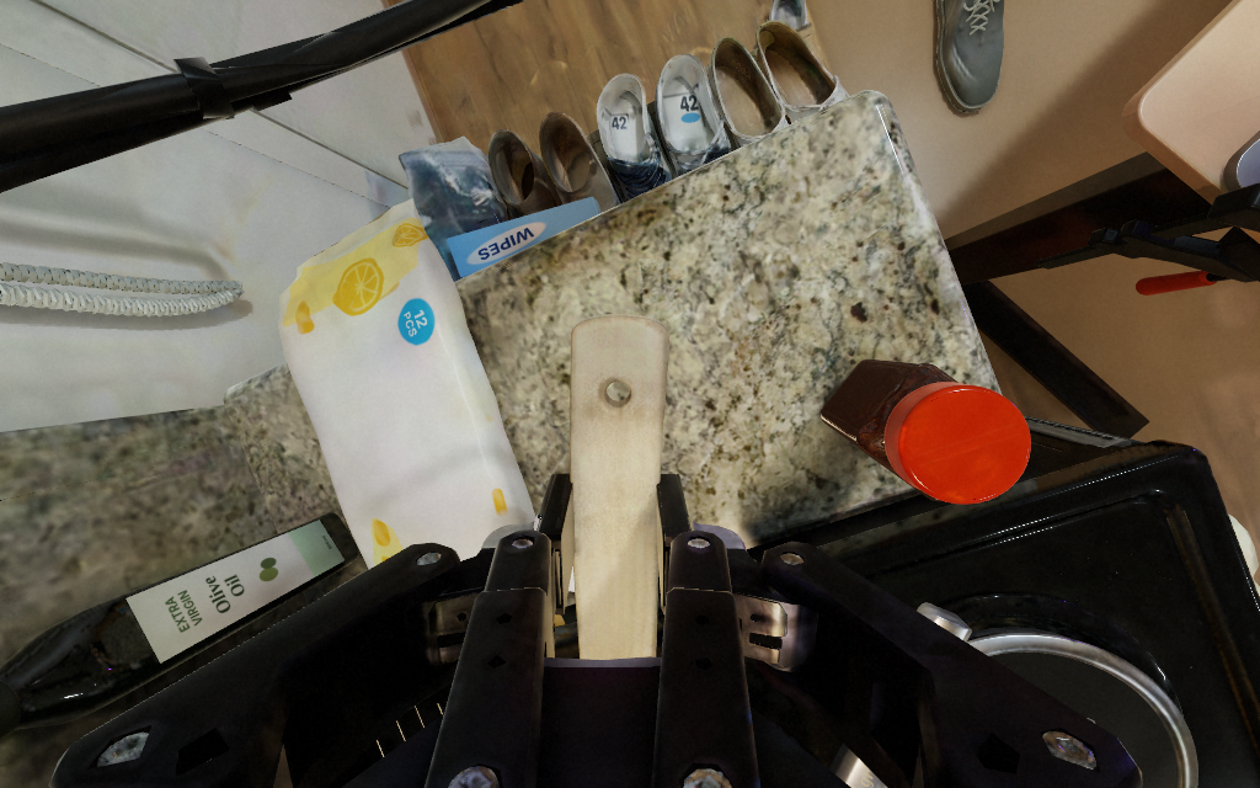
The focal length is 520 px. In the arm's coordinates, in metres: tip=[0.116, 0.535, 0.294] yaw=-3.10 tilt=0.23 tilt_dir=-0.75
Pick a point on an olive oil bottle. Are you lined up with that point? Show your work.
Olive oil bottle: pixel (86, 643)
Going straight down, the gripper lands at: (677, 408)
Gap right in the picture ≈ -0.297 m
Gap up in the picture ≈ -0.106 m
Picture right, in the arm's axes = (cos(yaw), sin(yaw)) = (cos(-3.10), sin(-3.10)) = (-0.999, -0.042)
Picture up, in the arm's axes = (-sin(yaw), cos(yaw)) = (0.042, -0.999)
Move = gap right × picture right + gap up × picture up = -0.297 × (-0.999, -0.042) + (-0.106) × (0.042, -0.999) = (0.292, 0.118) m
Goal = tip + move = (0.116, 0.535) + (0.292, 0.118) = (0.408, 0.653) m
Distance to move = √(0.292² + 0.118²) = 0.315 m
Lined up (within 0.02 m)? 0.315 ≥ 0.02, so no
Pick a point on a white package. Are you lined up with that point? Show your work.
White package: pixel (391, 482)
Going straight down, the gripper lands at: (677, 408)
Gap right in the picture ≈ -0.205 m
Gap up in the picture ≈ -0.051 m
Picture right, in the arm's axes = (cos(yaw), sin(yaw)) = (cos(-3.10), sin(-3.10)) = (-0.999, -0.042)
Picture up, in the arm's axes = (-sin(yaw), cos(yaw)) = (0.042, -0.999)
Move = gap right × picture right + gap up × picture up = -0.205 × (-0.999, -0.042) + (-0.051) × (0.042, -0.999) = (0.203, 0.060) m
Goal = tip + move = (0.116, 0.535) + (0.203, 0.060) = (0.319, 0.595) m
Distance to move = √(0.203² + 0.060²) = 0.212 m
Lined up (within 0.02 m)? 0.212 ≥ 0.02, so no
